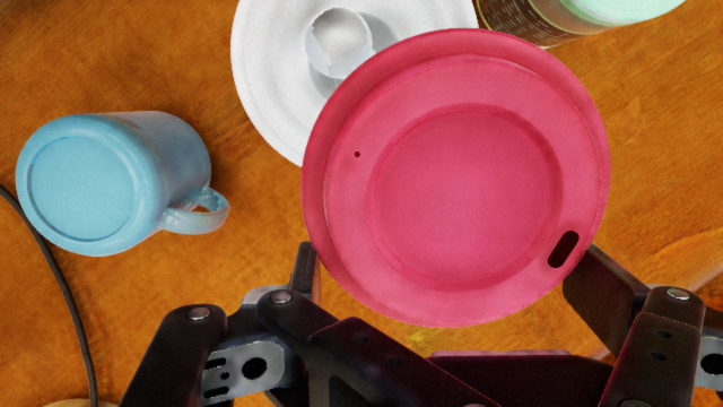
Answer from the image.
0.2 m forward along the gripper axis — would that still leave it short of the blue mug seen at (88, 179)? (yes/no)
no
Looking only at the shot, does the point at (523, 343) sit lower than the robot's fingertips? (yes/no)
yes
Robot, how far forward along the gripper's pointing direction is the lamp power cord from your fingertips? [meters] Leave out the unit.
0.146
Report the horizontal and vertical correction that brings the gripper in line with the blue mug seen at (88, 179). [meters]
0.172 to the left, 0.007 up
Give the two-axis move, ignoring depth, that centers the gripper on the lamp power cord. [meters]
0.235 to the left, 0.137 down
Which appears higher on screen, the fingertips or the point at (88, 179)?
the point at (88, 179)
